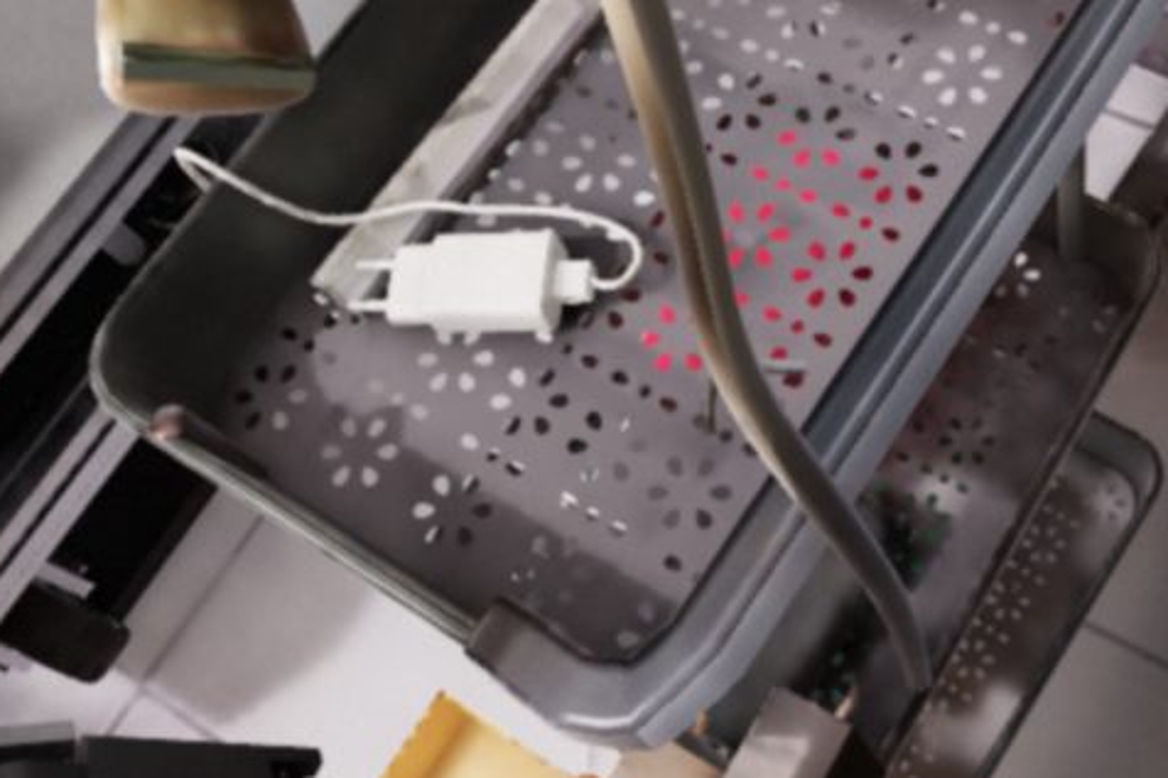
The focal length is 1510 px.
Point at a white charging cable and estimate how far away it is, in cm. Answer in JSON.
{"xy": [580, 283], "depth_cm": 57.2}
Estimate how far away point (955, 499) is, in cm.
81.6
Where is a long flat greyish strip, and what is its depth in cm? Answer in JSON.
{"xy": [472, 141], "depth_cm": 62.0}
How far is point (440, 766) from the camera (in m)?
0.899
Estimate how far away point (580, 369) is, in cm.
57.5
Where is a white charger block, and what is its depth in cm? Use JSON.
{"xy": [438, 271], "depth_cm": 58.0}
